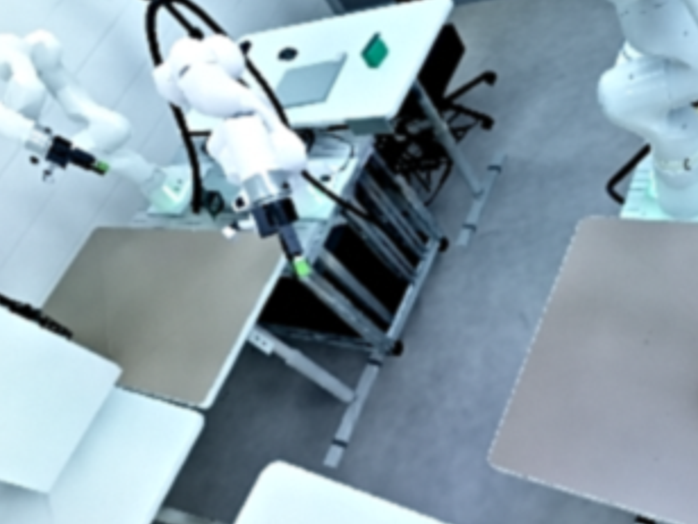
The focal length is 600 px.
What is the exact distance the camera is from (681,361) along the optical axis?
0.971m

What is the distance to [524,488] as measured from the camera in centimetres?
187.3

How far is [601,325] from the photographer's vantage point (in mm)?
1108

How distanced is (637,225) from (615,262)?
0.098 meters

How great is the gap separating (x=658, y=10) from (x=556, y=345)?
0.608m

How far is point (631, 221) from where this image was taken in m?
1.212

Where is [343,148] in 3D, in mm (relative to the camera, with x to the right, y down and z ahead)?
(7, -394, 2328)

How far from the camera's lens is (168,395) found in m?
1.949

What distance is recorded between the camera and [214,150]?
1950mm

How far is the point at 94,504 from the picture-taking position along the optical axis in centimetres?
185.2

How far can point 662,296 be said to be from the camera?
106.8 cm

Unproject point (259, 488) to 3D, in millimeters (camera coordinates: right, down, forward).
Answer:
(-194, 521, 1377)

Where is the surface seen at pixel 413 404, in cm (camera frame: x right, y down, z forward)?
(26.6, 57.8, 234.8)

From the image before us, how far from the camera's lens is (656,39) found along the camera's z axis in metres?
0.987
